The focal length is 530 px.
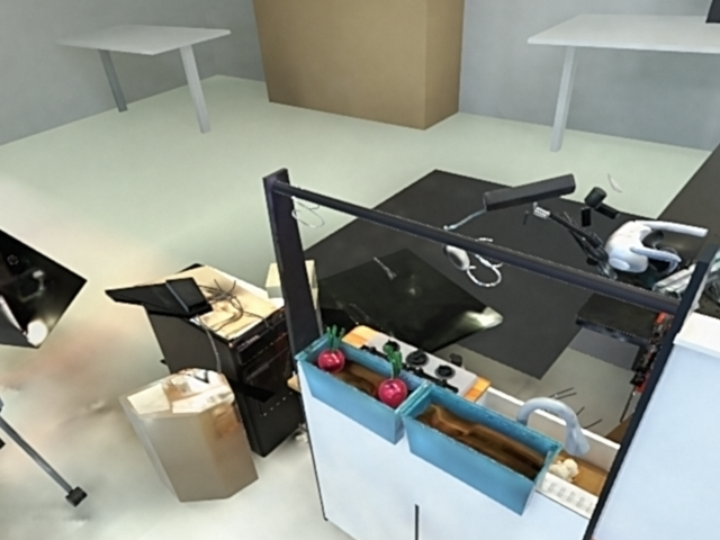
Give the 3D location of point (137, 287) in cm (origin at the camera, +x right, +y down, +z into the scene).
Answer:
(-73.6, 7.5, 170.9)

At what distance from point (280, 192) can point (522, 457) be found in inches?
24.39

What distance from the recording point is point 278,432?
5.676ft

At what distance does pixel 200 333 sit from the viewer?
1537 millimetres

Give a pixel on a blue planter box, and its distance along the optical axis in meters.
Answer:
(511, 478), 0.812 meters

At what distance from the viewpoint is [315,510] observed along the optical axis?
5.043 feet

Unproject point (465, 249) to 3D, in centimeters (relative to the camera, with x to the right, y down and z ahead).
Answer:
(14.2, -1.9, 75.5)

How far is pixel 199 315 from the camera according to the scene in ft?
5.090

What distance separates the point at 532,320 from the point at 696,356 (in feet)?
5.627

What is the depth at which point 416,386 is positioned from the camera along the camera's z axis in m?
1.001

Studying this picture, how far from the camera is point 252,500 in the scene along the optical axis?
5.178 feet

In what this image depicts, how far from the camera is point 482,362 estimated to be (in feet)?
6.852

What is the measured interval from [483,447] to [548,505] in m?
0.145

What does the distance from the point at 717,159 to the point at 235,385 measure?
164.9 cm

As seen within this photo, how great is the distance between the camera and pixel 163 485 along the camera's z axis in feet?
5.386
